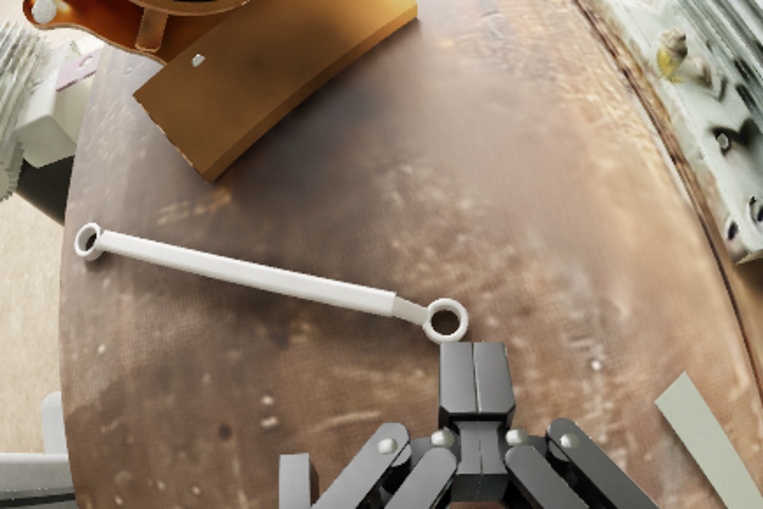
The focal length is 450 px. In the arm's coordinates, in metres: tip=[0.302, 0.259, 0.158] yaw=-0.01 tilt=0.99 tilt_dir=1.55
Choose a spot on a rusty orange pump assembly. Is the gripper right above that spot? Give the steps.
Rusty orange pump assembly: at (239, 23)
Where the gripper would land: (445, 384)
Offset right in the image ≈ -0.117 m
Offset up in the image ≈ 0.183 m
Image right, in the arm's axes = (cos(yaw), sin(yaw)) = (cos(-0.01), sin(-0.01)) = (1.000, -0.010)
Image up, in the arm's axes = (-sin(yaw), cos(yaw)) = (0.010, 1.000)
Move = offset right * image right + offset up * image up = -0.117 * (1.000, -0.010) + 0.183 * (0.010, 1.000) = (-0.115, 0.184) m
Target = tip + move = (0.302, 0.259) + (-0.115, 0.184) = (0.187, 0.443) m
Length of the move = sqrt((-0.115)^2 + 0.184^2) = 0.217 m
Lined up (within 0.02 m)? 0.217 >= 0.02, so no
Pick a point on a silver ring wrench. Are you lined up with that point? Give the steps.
Silver ring wrench: at (358, 302)
Where the gripper would land: (445, 384)
Offset right in the image ≈ -0.038 m
Offset up in the image ≈ 0.032 m
Image right, in the arm's axes = (cos(yaw), sin(yaw)) = (cos(-0.01), sin(-0.01)) = (1.000, -0.010)
Image up, in the arm's axes = (-sin(yaw), cos(yaw)) = (0.010, 1.000)
Move = offset right * image right + offset up * image up = -0.038 * (1.000, -0.010) + 0.032 * (0.010, 1.000) = (-0.038, 0.032) m
Target = tip + move = (0.302, 0.259) + (-0.038, 0.032) = (0.264, 0.291) m
Length of the move = sqrt((-0.038)^2 + 0.032^2) = 0.050 m
Lined up (within 0.02 m)? 0.050 >= 0.02, so no
